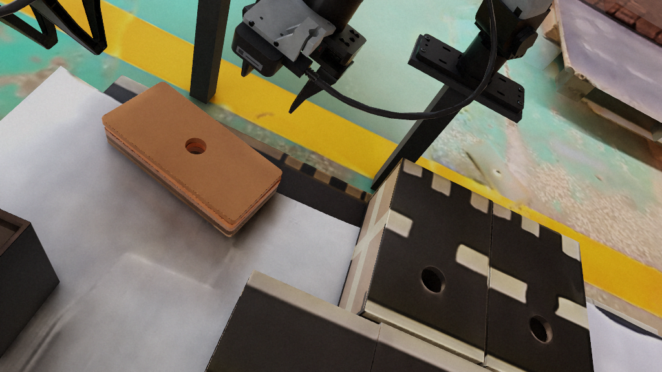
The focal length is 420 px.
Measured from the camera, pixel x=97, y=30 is 37 centimeters away.
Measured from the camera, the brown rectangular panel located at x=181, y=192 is 51 centimeters away.
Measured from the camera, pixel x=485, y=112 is 130 centimeters away.
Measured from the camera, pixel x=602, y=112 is 155 centimeters away.
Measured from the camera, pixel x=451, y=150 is 115 centimeters away.
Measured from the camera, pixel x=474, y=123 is 125 centimeters away.
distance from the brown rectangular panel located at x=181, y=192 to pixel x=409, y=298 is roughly 29 centimeters
